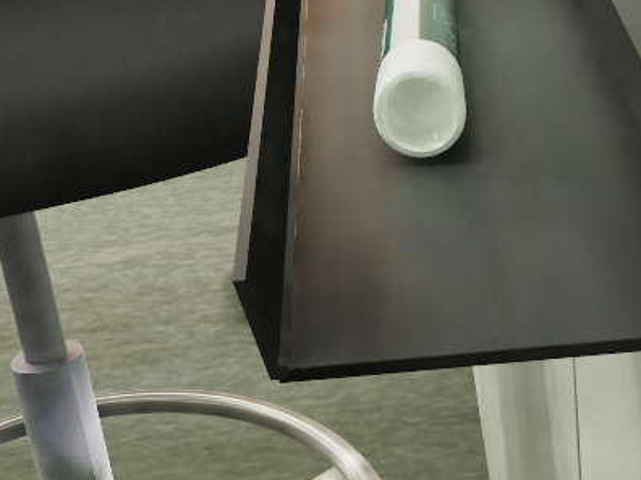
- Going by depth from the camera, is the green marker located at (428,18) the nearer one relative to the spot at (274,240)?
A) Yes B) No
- B)
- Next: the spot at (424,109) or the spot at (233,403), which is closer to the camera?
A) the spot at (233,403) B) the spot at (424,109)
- B)
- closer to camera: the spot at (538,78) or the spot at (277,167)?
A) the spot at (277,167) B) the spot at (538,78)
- A)
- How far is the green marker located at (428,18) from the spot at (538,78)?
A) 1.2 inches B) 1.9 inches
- A)
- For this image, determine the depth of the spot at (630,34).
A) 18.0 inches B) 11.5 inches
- B)
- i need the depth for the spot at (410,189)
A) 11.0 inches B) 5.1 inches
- A)
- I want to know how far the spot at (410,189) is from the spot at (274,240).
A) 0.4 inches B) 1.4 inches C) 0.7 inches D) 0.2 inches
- B)
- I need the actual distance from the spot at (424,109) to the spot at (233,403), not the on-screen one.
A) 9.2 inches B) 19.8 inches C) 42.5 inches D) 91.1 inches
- C)
